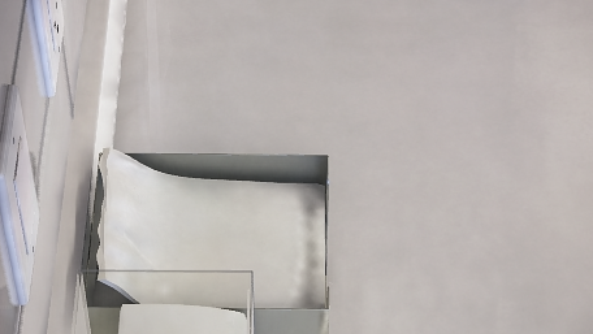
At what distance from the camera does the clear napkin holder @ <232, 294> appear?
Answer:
about 112.5 centimetres
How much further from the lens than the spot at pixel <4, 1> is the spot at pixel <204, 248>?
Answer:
about 22.0 centimetres
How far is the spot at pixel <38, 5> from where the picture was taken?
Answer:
about 108.3 centimetres
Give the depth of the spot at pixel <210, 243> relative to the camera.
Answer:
about 120.6 centimetres
